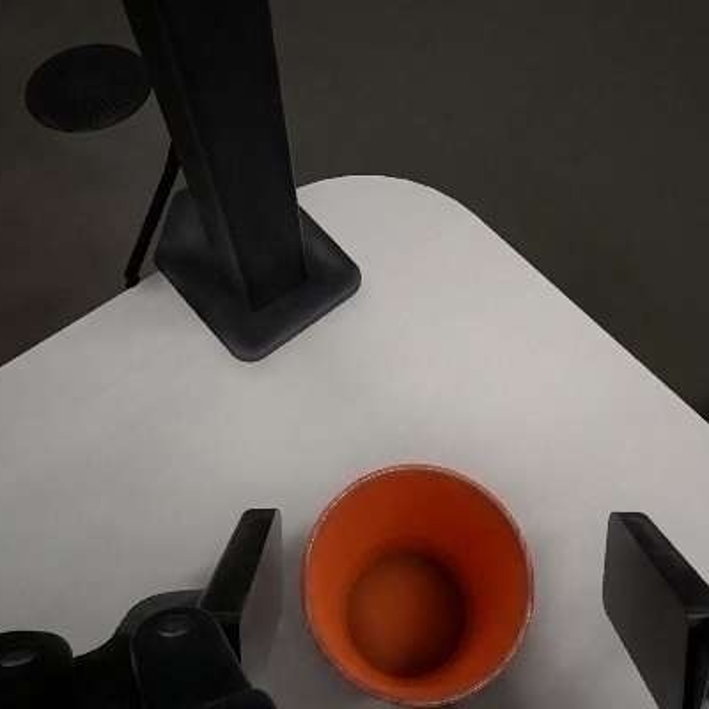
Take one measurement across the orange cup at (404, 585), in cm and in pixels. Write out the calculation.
Physical size: about 4.1 cm
Edges: (299, 585), (535, 585)
Size in the image = 535 - 299 = 236 px
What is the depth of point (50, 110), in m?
1.140
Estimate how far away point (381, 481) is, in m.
0.131
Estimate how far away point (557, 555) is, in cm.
17.5
